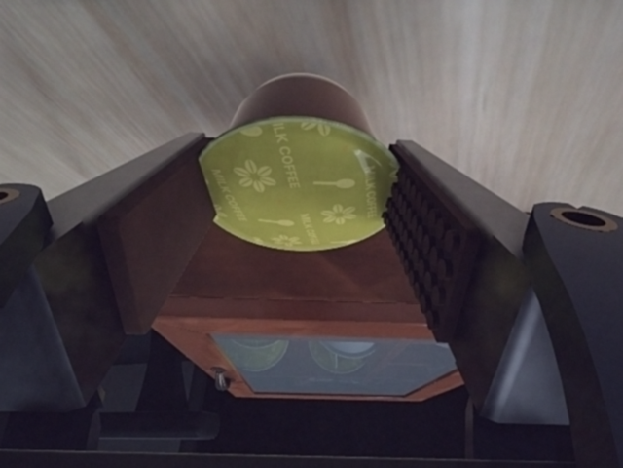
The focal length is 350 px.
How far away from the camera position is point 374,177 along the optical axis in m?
0.082

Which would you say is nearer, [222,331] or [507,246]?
[507,246]

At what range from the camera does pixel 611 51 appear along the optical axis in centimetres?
10.7

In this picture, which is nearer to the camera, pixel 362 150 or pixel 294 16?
pixel 362 150

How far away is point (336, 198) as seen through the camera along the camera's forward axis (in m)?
0.087

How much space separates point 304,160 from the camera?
0.252 ft

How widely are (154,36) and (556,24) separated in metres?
0.117

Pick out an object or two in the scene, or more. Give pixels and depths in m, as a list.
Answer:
- green topped coffee capsule (311, 174): 0.080 m

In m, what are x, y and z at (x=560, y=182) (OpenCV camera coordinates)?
(0.112, -0.023, 0.160)

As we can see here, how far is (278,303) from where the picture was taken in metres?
0.150

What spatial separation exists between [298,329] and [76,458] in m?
0.140

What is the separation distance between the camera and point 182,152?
0.254 feet

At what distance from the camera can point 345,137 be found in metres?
0.073

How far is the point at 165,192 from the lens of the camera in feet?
0.202

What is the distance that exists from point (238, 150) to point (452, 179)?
44 millimetres

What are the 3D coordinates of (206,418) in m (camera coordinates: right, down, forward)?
(-0.171, 0.301, 0.578)

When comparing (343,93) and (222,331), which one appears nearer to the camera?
(343,93)

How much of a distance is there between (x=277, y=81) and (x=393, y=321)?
10.4cm
